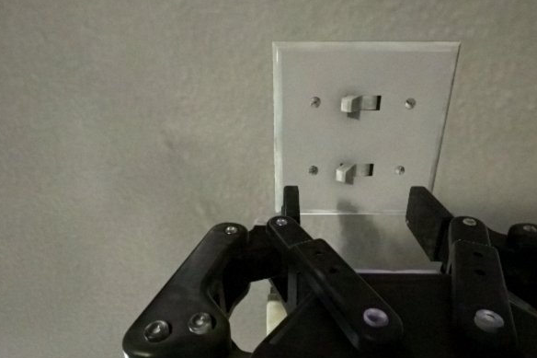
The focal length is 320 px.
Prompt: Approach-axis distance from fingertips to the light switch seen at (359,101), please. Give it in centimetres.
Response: Estimated 5.2 centimetres.

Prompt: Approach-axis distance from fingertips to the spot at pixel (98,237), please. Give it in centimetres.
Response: Estimated 5.8 centimetres.

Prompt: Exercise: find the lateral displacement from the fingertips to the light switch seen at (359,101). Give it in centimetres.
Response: It's 1.1 centimetres to the right.

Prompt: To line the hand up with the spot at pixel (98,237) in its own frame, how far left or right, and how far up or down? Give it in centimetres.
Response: It's 18.2 centimetres to the left and 6.1 centimetres down in the gripper's frame.

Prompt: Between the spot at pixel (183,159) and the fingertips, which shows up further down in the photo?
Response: The fingertips are further down in the photo.

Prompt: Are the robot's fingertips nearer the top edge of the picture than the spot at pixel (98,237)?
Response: Yes.

